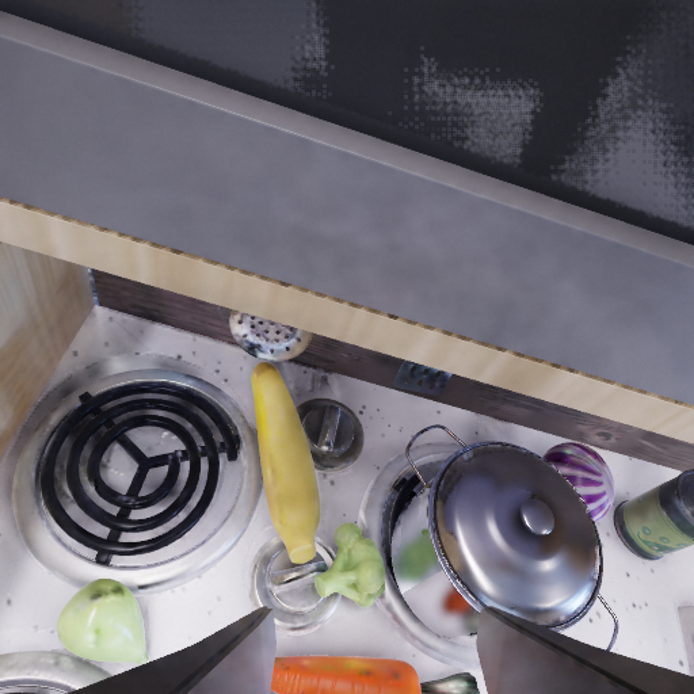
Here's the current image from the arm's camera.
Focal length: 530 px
How distant is the yellow banana at pixel <278, 415> from the green can at pixel <655, 533>?
A) 6.5 cm
B) 13.0 cm
C) 25.9 cm
C) 25.9 cm
how far apart the surface at <201, 209> and the surface at <469, 323>
A) 1.9 cm
B) 5.5 cm
C) 3.2 cm
B) 5.5 cm
Which is the more faraway one, the green vegetable at pixel <80, 626> or the yellow banana at pixel <278, 415>?
A) the green vegetable
B) the yellow banana
B) the yellow banana
Say the depth of the green broccoli at pixel <366, 584>.
A) 113.1 cm
B) 13.6 cm
C) 27.6 cm
D) 55.9 cm
C) 27.6 cm
Please report the distance between the lens and the silver pot at pixel <433, 601>.
A) 26.1 cm
B) 18.3 cm
C) 37.0 cm
D) 52.6 cm
A) 26.1 cm
